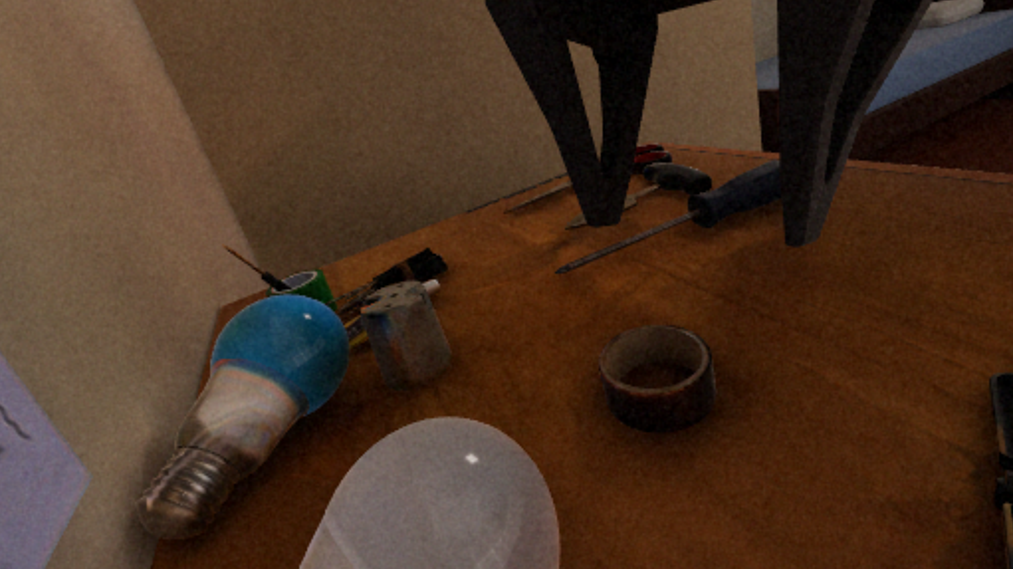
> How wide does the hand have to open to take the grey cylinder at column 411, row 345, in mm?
approx. 32mm
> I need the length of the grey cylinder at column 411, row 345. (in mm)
approx. 52mm
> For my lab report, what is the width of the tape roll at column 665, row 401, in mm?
approx. 41mm
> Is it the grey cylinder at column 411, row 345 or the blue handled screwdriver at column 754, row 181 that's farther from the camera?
the blue handled screwdriver
